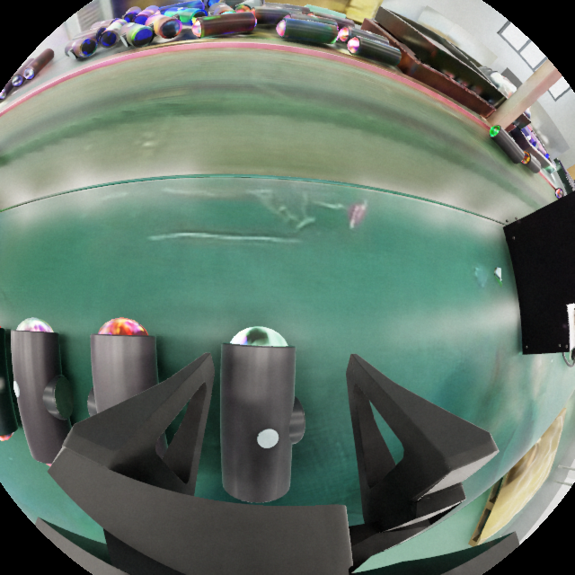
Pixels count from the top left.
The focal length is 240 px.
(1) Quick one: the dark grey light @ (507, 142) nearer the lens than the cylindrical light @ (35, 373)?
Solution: nope
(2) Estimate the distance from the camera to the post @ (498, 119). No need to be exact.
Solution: 12 inches
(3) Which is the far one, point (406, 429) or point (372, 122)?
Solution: point (372, 122)
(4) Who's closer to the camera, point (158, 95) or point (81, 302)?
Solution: point (81, 302)
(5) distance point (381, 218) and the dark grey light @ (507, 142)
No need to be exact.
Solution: 20 inches
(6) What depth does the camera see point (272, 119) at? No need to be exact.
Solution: 8 inches
